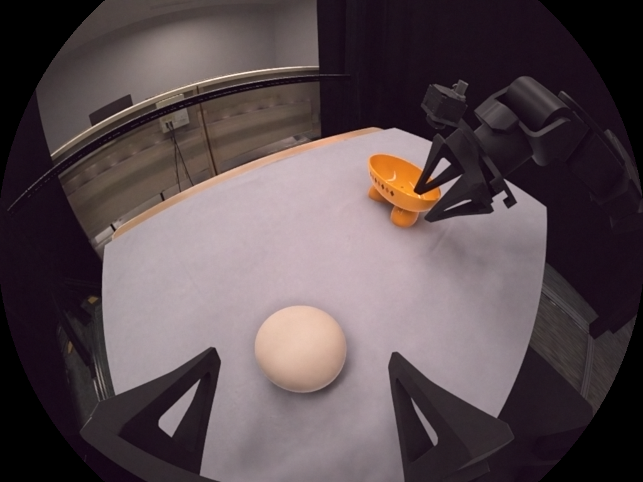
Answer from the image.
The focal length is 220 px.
In this image, the depth of the surface at x=491, y=358 is roughly 15.2 cm.
The range from the camera to the surface at x=564, y=224 is 74.6 cm.
Judging by eye, the surface at x=480, y=407 is 12.1 cm from the camera.
The distance from the camera to the surface at x=184, y=234 is 27.4 cm.
The distance of the surface at x=473, y=331 from the surface at x=184, y=234 is about 37.2 cm.
The camera sees the surface at x=283, y=196 at a depth of 33.3 cm.
